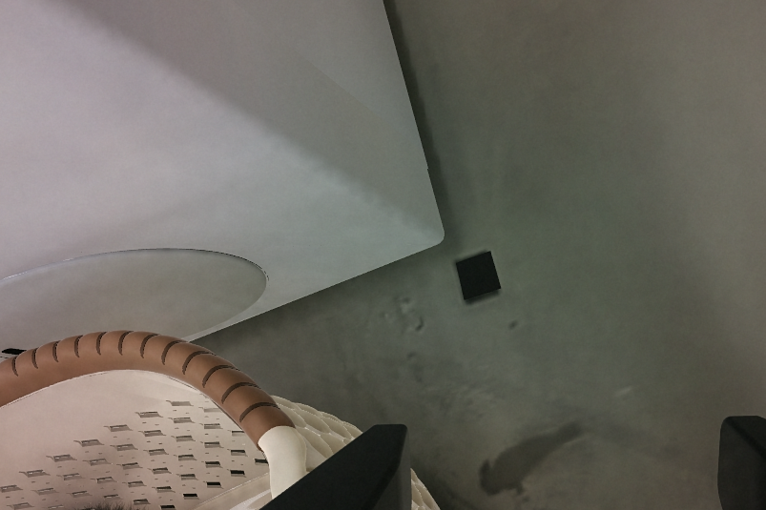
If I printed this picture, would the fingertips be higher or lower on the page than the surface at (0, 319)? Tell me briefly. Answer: The fingertips are lower in the picture.
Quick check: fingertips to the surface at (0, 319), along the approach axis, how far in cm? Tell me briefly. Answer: The surface at (0, 319): 19.5 cm.
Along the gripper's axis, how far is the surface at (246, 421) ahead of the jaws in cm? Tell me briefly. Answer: 10.9 cm ahead.
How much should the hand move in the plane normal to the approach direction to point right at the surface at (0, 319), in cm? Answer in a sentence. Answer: Move the gripper 16.8 cm to the left and 5.2 cm down.
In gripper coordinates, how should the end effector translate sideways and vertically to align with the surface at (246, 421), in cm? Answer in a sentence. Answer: The in-plane displacement from the gripper axis to the surface at (246, 421) amounts to 6.5 cm to the left and 4.8 cm down.
